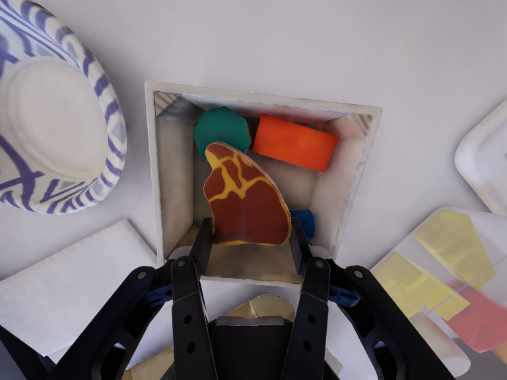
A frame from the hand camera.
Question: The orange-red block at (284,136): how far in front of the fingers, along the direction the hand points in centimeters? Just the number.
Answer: 1.8

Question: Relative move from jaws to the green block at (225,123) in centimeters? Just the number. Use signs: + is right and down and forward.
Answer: -1.7, -7.8, 1.0

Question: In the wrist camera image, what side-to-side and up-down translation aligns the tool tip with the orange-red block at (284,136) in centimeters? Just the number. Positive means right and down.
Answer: 2.4, -6.7

